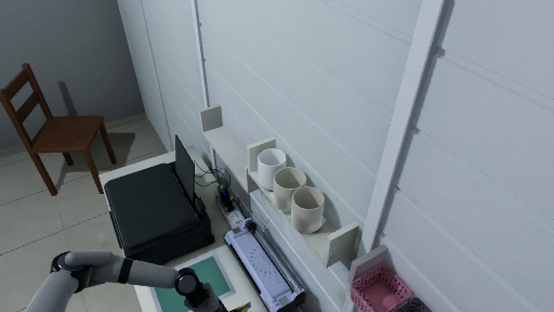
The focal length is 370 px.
- nearest pick (the cream mug at <301, 216>, the white cup at <272, 161>): the cream mug
- distant one of the point at <75, 205>, the pink basket at <382, 296>: the point at <75, 205>
- greater camera distance (the black machine at <142, 207>, the point at <30, 256>): the point at <30, 256>
- viewer distance to the point at <331, 309>: 1.21 m
- the point at <187, 0> vs the point at <522, 216> closest: the point at <522, 216>
- viewer distance to the point at <482, 172>: 0.57 m
